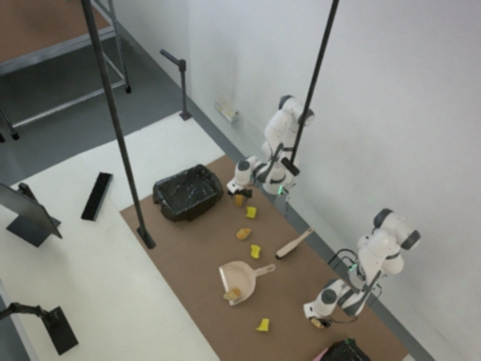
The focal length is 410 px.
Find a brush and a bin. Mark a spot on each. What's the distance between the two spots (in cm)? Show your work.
Brush: pixel (281, 252), depth ≈ 233.0 cm
Bin: pixel (191, 187), depth ≈ 251.1 cm
Offset across the image ≈ 64.9 cm
Depth offset = 251.1 - 233.0 = 18.1 cm
Straight-line distance = √(offset across the image² + depth offset²) = √(64.9² + 18.1²) = 67.4 cm
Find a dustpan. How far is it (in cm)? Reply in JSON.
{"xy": [229, 277], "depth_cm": 226.7}
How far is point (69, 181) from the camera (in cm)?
256.8
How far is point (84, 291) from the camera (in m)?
2.170
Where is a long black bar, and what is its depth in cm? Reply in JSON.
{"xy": [100, 185], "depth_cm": 254.2}
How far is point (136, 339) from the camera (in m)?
2.048
